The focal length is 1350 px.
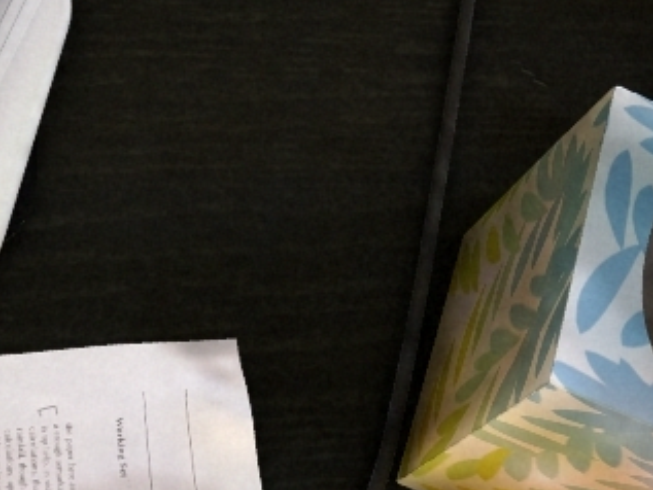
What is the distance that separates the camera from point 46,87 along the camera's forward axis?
520mm

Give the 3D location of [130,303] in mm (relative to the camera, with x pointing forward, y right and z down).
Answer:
(507, -74, 22)

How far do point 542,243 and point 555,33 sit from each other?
0.191 metres

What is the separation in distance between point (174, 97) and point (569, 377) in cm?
21.9

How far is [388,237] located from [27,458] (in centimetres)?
17.1

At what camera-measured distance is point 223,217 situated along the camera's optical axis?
0.532 m

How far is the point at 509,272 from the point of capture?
47.8cm

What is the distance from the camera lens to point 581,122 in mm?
467

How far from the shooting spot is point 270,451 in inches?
19.75

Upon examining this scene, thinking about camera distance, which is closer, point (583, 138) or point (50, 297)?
point (583, 138)

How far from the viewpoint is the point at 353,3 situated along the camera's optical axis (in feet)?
1.936

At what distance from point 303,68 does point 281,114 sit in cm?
2.5

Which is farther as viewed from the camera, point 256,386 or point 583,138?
point 256,386

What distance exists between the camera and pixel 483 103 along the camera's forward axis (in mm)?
590

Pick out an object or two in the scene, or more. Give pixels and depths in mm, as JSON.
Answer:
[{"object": "black cable", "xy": [439, 165], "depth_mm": 565}]

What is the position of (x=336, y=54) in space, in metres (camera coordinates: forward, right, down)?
(0.577, 0.004, -0.081)

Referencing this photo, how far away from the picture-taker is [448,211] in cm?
56.4
